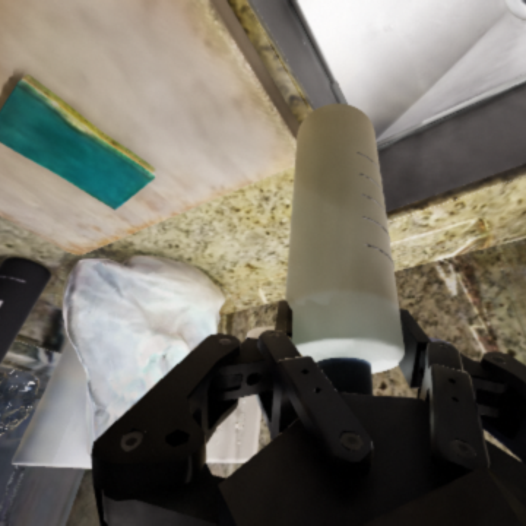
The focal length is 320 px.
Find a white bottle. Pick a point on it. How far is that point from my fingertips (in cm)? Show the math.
Where the fingertips would meet: pixel (339, 320), depth ≈ 17.4 cm
White bottle: pixel (322, 282), depth ≈ 15.0 cm
Forward = object depth - fingertip depth = 15.0 - 17.4 = -2.4 cm
Right of the fingertips ≈ -1.1 cm
Down from the fingertips ≈ -2.2 cm
Straight-line distance = sqrt(forward^2 + right^2 + down^2) = sqrt((-2.4)^2 + (-1.1)^2 + (-2.2)^2) = 3.4 cm
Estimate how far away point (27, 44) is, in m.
0.23
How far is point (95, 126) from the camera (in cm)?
28.3
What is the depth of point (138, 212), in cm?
37.5
